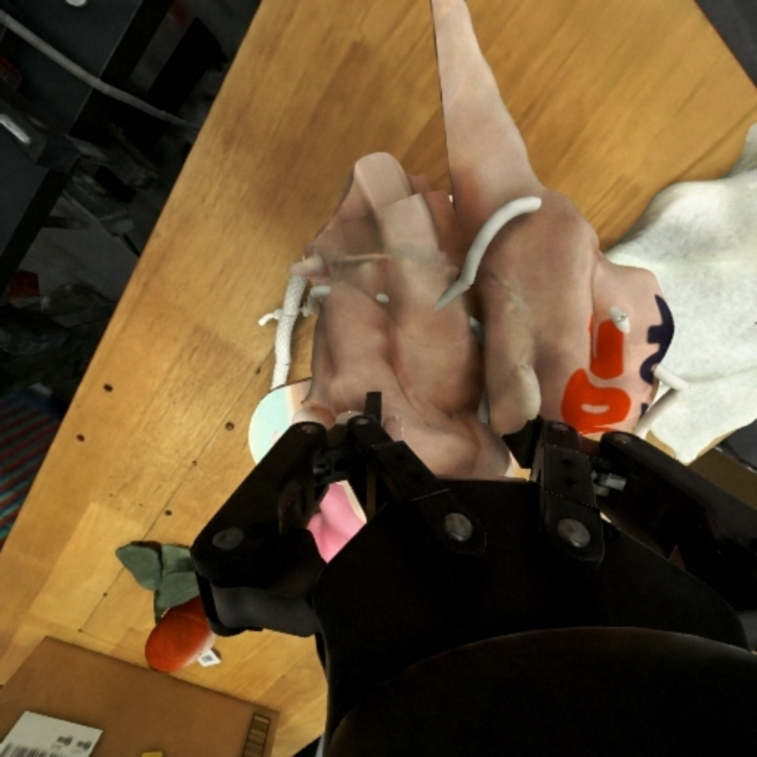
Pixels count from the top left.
Q: Tell me the sideways offset of the thick white rope seen at (283, 328) relative to the end effector. (Unit: centimeters)
A: I'd say 11.8 cm left.
Q: Distance the end effector must still advance to draw even with the thick white rope seen at (283, 328)? (Unit: centimeters)
A: Something like 13.4 cm.
